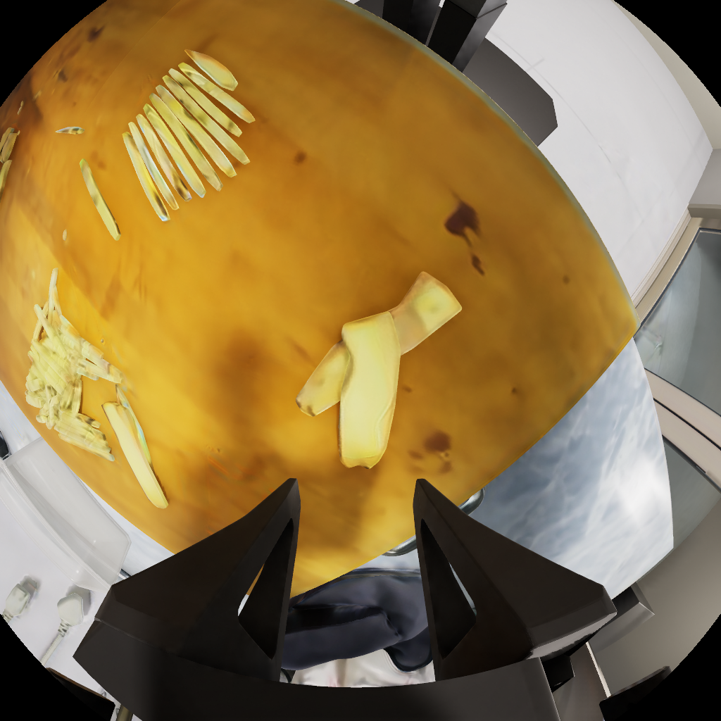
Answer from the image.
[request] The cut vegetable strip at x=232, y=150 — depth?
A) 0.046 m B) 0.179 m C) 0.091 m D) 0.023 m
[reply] C
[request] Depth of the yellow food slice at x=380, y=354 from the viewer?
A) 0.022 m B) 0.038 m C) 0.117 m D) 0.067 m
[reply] C
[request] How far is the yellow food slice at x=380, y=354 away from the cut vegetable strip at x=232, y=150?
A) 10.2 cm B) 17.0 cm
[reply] A
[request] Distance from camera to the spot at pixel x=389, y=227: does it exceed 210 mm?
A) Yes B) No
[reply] B
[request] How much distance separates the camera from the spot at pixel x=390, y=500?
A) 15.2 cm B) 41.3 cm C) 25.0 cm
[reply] A
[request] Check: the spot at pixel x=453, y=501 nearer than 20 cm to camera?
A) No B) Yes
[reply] B
